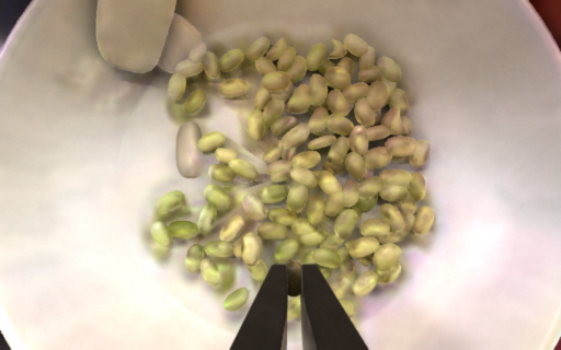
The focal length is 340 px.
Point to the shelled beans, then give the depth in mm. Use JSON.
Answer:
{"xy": [316, 103], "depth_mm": 138}

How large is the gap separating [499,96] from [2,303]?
18.5 cm

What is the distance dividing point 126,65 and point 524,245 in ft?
0.526

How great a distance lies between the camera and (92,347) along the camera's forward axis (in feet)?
0.386

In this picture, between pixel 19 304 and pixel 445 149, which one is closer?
pixel 19 304

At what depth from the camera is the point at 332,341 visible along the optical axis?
0.068 metres

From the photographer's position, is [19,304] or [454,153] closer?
[19,304]

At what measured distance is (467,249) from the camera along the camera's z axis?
13.2 centimetres

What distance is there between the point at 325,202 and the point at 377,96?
0.047 m

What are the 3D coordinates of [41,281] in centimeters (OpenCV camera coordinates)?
(-8.2, 3.7, 11.8)

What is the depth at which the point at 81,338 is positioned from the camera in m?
0.117

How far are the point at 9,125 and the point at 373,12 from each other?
0.143m

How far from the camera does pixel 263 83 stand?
0.456 ft

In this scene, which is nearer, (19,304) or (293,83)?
(19,304)

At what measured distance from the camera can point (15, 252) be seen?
116 mm

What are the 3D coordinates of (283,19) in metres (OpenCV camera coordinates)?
(0.001, -0.066, 0.145)

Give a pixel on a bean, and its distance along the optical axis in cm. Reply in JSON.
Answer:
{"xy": [172, 202], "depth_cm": 13.9}

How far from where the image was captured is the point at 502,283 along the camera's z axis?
4.80 inches

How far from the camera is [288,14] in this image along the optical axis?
0.145 m
